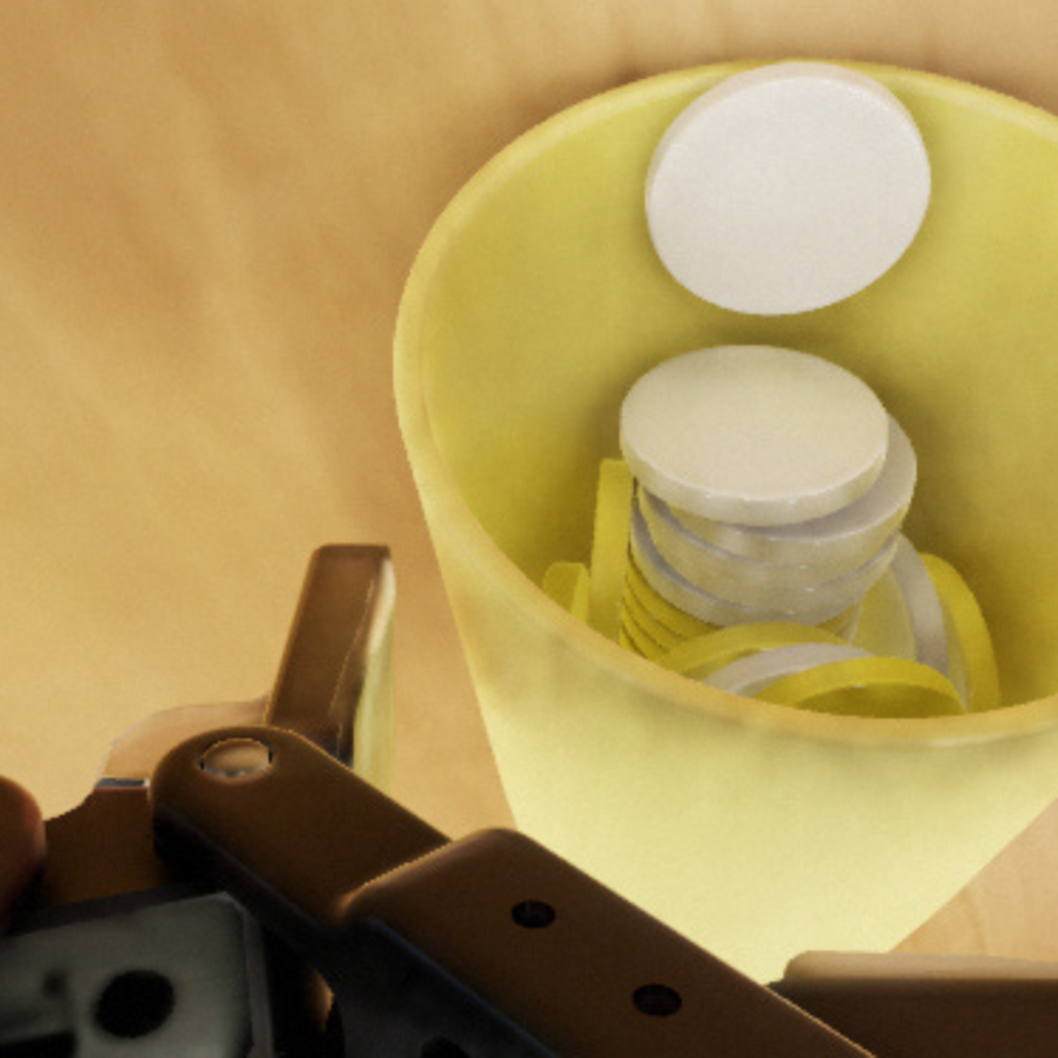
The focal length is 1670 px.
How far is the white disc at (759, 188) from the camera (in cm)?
17.1
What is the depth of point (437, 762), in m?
0.255
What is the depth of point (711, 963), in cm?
8.6
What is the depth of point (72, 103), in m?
0.170
